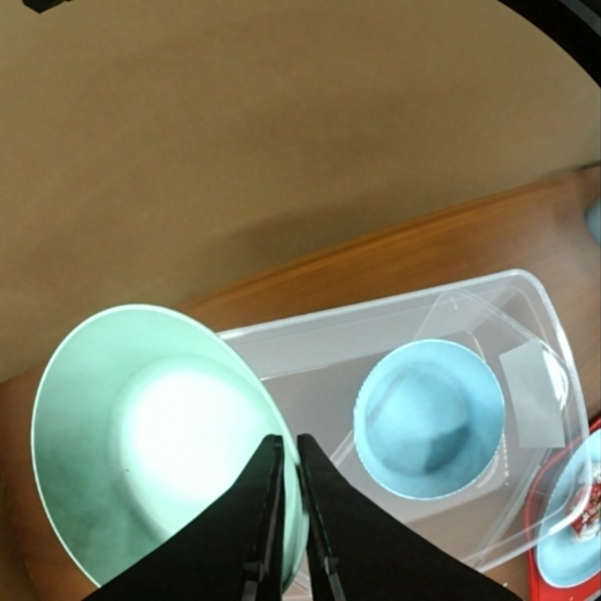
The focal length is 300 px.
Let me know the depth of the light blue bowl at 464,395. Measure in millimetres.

Somewhere near 225 mm.

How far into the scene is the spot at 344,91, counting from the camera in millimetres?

Close to 153 mm.

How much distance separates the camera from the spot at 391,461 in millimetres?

About 216 mm from the camera.

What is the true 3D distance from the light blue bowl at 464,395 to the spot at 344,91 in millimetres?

They're about 253 mm apart.

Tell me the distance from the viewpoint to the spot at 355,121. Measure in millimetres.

Maybe 178 mm.

